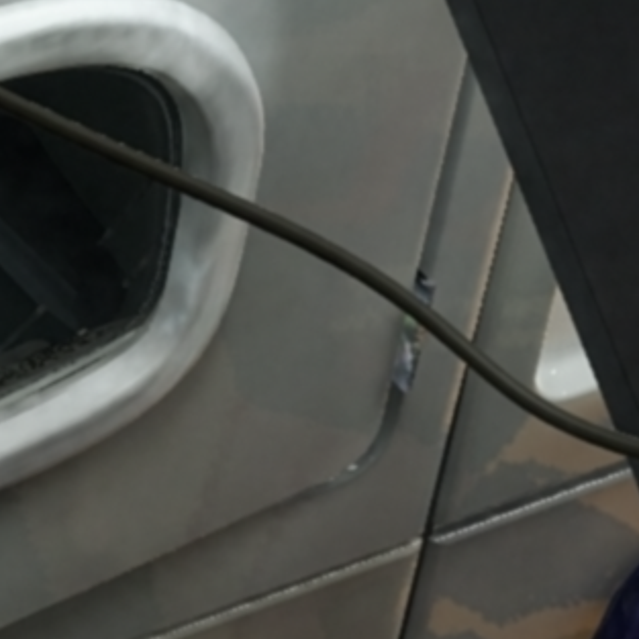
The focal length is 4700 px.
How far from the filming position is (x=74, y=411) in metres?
1.980

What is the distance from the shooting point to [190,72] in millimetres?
1880

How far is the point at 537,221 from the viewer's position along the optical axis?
1337 mm

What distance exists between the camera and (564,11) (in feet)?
4.556

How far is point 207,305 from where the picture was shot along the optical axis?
6.524ft

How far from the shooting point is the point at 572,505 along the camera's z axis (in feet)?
7.573

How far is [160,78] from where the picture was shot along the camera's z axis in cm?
188.6
